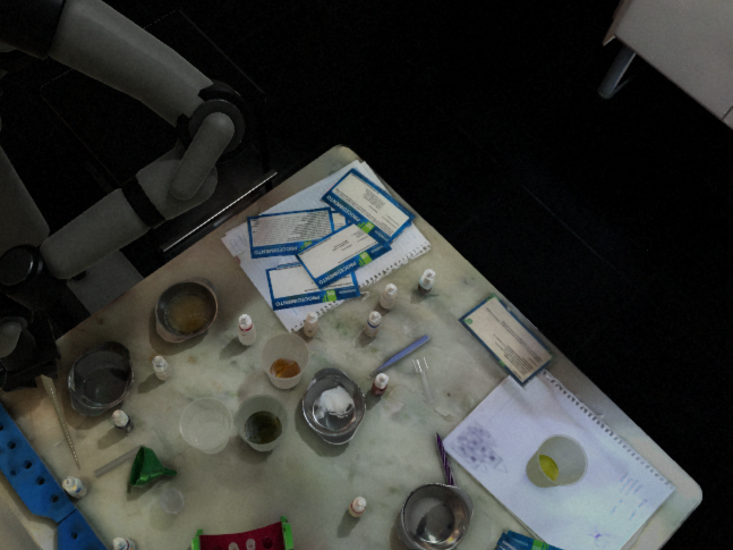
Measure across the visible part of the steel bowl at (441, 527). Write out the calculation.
Actual size ≈ 9.4 cm
Edges: (401, 511), (468, 524)
Size in pixels = √((468 - 401)² + (524 - 511)²) = 68 px
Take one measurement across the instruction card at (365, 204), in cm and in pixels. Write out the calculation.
Actual size ≈ 13.9 cm
Edges: (336, 182), (401, 232)
Size in pixels = √((401 - 336)² + (232 - 182)²) = 82 px
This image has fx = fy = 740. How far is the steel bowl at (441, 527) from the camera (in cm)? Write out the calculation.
Depth = focal length · actual size / size in pixels = 740 · 9.4 / 68 = 102.3 cm
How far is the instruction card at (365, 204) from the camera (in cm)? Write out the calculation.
Depth = focal length · actual size / size in pixels = 740 · 13.9 / 82 = 125.4 cm
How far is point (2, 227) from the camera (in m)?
1.03
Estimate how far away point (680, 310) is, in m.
2.10
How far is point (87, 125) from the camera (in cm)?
164.2
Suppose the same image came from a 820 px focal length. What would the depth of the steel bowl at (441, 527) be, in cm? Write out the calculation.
Depth = focal length · actual size / size in pixels = 820 · 9.4 / 68 = 113.4 cm
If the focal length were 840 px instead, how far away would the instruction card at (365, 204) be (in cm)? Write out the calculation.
Depth = focal length · actual size / size in pixels = 840 · 13.9 / 82 = 142.4 cm
